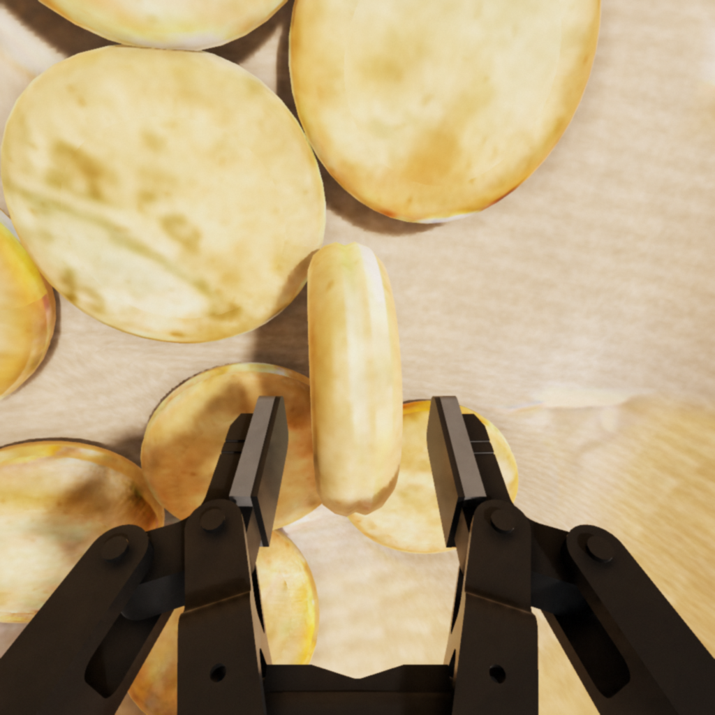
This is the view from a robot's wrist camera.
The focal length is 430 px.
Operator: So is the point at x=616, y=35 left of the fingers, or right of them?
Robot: Right
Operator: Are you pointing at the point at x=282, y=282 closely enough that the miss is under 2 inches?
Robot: Yes
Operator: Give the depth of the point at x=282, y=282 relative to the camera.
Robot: About 6.2 inches
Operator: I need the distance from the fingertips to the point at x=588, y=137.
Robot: About 5.3 inches
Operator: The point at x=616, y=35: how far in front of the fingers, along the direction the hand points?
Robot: About 3.3 inches
